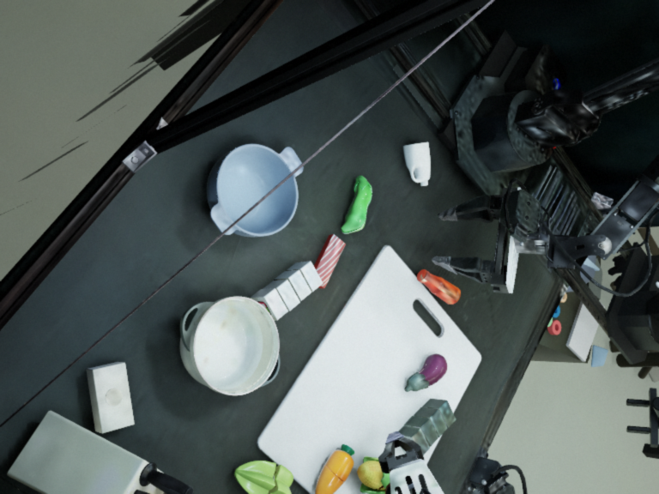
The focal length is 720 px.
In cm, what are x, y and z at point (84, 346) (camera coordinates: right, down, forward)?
(-27.8, 11.2, 82.2)

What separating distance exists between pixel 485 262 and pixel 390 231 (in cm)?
17.3

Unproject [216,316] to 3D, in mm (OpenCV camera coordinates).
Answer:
(-144, 88, 922)

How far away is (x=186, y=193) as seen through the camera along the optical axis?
3.005 feet

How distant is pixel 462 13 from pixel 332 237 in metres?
0.587

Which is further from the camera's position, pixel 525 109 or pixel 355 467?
pixel 525 109

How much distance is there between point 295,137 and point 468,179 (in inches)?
14.10

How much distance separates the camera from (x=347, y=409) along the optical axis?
3.384ft

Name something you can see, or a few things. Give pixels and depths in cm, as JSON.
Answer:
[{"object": "red striped block", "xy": [326, 262], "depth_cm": 102.5}, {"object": "cream container", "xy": [238, 346], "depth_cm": 93.7}, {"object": "white container", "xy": [411, 152], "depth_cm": 113.1}, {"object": "rectangular block", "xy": [115, 415], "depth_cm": 81.3}, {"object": "white sushi slice", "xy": [297, 280], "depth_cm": 96.1}]

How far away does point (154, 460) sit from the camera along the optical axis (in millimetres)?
860

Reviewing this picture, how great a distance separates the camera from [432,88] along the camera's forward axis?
3.866 ft

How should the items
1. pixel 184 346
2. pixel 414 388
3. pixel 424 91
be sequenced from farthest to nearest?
pixel 424 91, pixel 414 388, pixel 184 346

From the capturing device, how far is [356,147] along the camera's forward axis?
1094 millimetres

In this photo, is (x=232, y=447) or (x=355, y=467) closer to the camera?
(x=232, y=447)

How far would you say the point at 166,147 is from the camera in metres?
0.823

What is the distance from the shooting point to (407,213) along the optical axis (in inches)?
45.11

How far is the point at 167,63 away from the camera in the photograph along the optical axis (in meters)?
1.711

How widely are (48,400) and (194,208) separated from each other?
0.286 m
